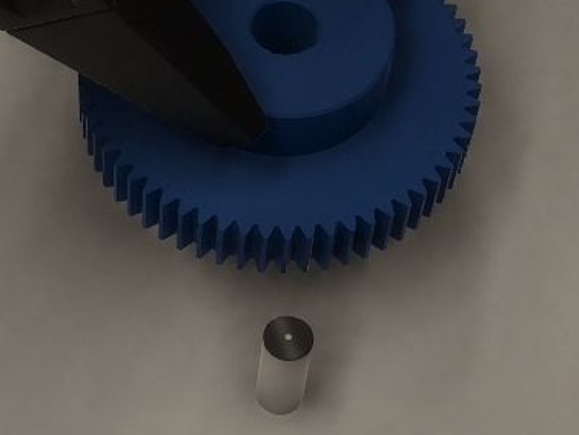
**Say which is nearer to the lens: the spot at pixel (x=171, y=180) or the spot at pixel (x=516, y=42).**
The spot at pixel (x=171, y=180).

**For this image, determine the depth of the spot at pixel (x=512, y=157). In inches, please. Round it. Write numbers in words.**
Twelve inches.

**distance camera the spot at pixel (x=303, y=420)
In inches, please. Round it. Write numbers in words.**
Eleven inches.

**Find the distance between the spot at pixel (x=447, y=13) and the spot at pixel (x=162, y=355). In inches, please. Round it. Write numbers in words.**
Three inches.

**Find the distance between the spot at pixel (x=162, y=355) and the camera. In inches, please. Round it. Write numbers in words.**
Eleven inches.

**Work out how far the spot at pixel (x=447, y=13) is from the camera's viewpoint. In inches, please. Round it. Write numbers in words.**
Eleven inches.

**Please tell me the depth of the spot at pixel (x=496, y=99) as seen from the camera. In inches, please. Round it. Write numbers in words.**
Thirteen inches.

**Judging from the image, how far is the spot at pixel (x=171, y=180) from the spot at pixel (x=512, y=157) in inches? Round it. Write numbers in words.**
Three inches.

